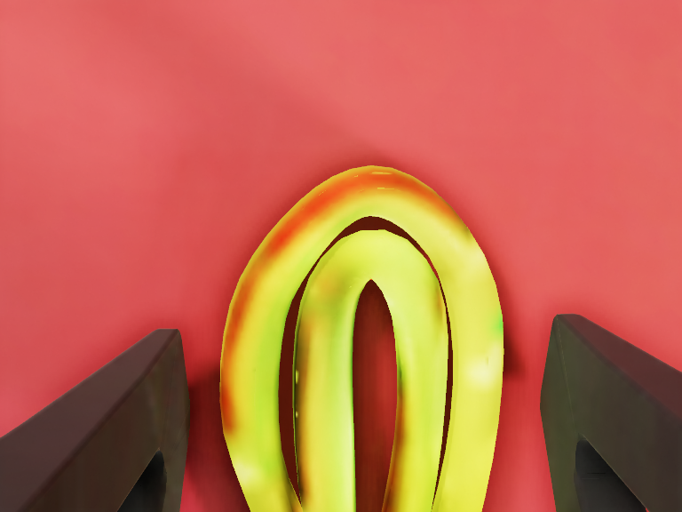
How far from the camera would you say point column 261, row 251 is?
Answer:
Looks like 9.4 cm.
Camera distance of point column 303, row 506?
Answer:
Looks like 9.8 cm.
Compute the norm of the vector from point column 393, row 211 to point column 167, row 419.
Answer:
Close to 3.4 cm.
